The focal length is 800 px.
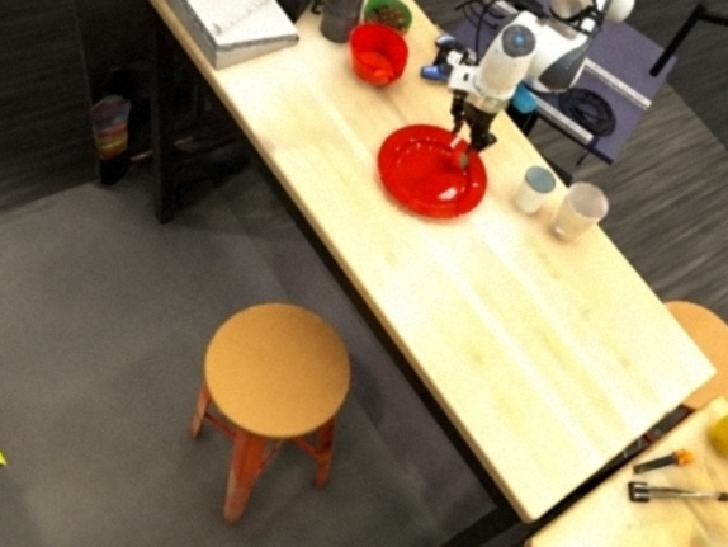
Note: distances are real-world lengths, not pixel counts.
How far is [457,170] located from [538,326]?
1.376 ft

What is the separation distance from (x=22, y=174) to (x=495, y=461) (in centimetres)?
200.5

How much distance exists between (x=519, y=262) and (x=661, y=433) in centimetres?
137.7

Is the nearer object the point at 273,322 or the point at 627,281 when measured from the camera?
the point at 627,281

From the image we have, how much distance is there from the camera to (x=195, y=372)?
257.3cm

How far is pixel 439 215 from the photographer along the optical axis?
69.33 inches

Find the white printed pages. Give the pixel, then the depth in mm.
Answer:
(275, 29), 1890 mm

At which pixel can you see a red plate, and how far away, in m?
[412, 150], 1.860 m

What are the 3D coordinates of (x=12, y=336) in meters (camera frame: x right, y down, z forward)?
(-1.049, 0.193, 2.524)

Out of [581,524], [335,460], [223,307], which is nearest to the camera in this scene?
[581,524]

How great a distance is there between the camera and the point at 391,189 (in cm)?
176.7

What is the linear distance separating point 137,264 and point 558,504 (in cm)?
156.1

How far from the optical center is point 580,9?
2165 millimetres

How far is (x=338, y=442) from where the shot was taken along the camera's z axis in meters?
2.543

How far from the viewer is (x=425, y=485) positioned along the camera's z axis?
2.524 m

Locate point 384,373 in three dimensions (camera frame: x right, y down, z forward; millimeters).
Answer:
(73, 338, 2692)

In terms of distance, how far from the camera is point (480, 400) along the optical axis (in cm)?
158.8

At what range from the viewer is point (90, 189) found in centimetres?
282.9

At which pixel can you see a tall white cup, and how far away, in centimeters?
[586,211], 182.3 centimeters

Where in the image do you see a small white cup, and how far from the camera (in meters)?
[537, 178], 1.830 meters

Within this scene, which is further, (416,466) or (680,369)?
(416,466)
